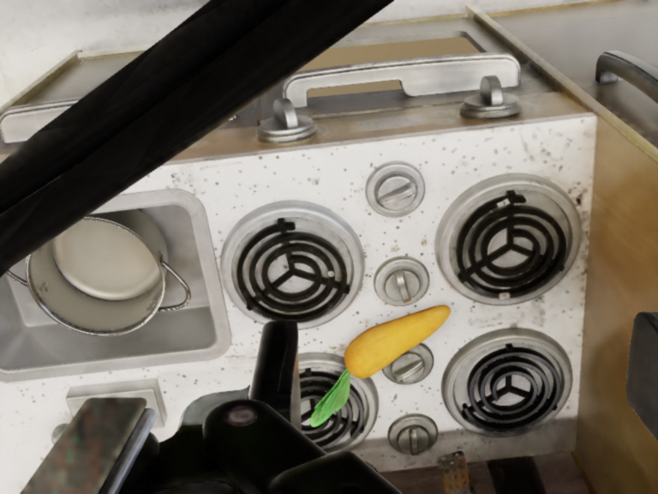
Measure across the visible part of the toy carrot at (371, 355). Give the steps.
Actual size ≈ 4.2 cm
Opposite edges: (356, 336), (382, 369)
Apparent size = √((382 - 356)² + (369 - 336)²) = 42 px
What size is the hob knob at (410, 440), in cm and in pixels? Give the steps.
Actual size ≈ 3.6 cm
Opposite edges: (401, 450), (424, 427)
Apparent size = √((424 - 401)² + (450 - 427)²) = 33 px
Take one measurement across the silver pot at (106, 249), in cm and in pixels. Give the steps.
Actual size ≈ 13.3 cm
Opposite edges: (50, 318), (164, 241)
Apparent size = √((164 - 50)² + (318 - 241)²) = 138 px
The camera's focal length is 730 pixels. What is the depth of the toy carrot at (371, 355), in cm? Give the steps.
Depth = focal length × actual size / apparent size = 730 × 4.2 / 42 = 73.0 cm
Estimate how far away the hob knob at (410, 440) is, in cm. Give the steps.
Depth = focal length × actual size / apparent size = 730 × 3.6 / 33 = 79.6 cm
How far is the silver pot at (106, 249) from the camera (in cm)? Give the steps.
Depth = focal length × actual size / apparent size = 730 × 13.3 / 138 = 70.4 cm
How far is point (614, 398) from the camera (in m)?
0.663
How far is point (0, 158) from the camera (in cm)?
71.7
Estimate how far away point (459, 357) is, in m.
0.733
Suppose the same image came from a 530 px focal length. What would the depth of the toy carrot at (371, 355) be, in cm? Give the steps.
Depth = focal length × actual size / apparent size = 530 × 4.2 / 42 = 53.0 cm
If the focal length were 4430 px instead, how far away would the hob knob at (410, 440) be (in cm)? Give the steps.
Depth = focal length × actual size / apparent size = 4430 × 3.6 / 33 = 483.3 cm
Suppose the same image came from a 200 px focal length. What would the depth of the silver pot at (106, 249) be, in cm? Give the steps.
Depth = focal length × actual size / apparent size = 200 × 13.3 / 138 = 19.3 cm
